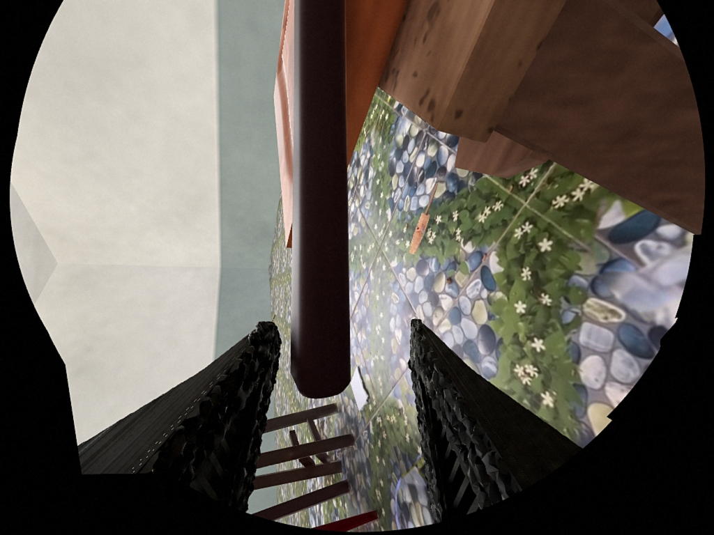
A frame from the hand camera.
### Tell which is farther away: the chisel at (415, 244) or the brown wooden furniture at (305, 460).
brown wooden furniture

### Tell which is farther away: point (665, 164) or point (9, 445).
point (665, 164)

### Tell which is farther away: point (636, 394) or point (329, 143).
point (329, 143)

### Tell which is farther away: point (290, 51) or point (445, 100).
point (290, 51)

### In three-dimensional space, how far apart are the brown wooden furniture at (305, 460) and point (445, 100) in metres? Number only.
1.40

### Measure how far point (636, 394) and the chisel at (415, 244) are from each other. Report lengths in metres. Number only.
0.78

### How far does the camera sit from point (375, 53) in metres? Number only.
0.10

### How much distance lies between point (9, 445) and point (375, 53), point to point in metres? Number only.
0.12

